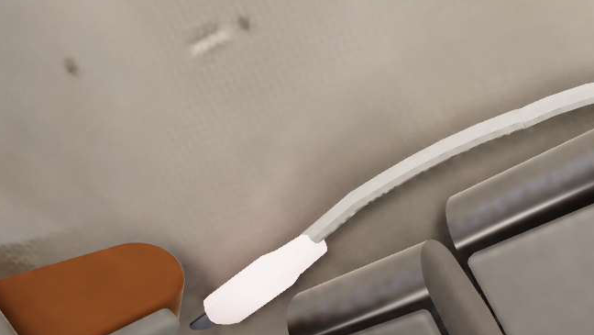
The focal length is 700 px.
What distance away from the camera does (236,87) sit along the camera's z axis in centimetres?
12.9

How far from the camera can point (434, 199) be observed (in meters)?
0.13

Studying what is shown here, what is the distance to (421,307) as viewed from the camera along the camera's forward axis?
0.11 metres

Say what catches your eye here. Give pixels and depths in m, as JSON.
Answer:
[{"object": "white plug", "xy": [287, 268], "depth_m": 0.129}, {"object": "white cord", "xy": [349, 203], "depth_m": 0.122}]

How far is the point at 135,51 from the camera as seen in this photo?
0.424ft

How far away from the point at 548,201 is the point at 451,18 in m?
0.04

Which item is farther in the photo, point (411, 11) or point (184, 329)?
point (184, 329)

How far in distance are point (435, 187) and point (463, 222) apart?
0.02m

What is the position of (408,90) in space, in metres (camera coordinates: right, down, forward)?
(0.020, -0.014, 0.125)

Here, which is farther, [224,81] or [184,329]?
[184,329]

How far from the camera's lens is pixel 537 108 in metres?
0.11

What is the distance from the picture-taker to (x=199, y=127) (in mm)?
134

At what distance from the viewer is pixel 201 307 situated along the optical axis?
15.0cm

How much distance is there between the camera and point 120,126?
0.14m

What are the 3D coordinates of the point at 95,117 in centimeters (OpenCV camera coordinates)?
(-4.0, -1.0, 13.6)

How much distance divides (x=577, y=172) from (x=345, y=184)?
0.05m

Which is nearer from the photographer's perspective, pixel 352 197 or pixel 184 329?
pixel 352 197

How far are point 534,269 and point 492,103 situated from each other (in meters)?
0.04
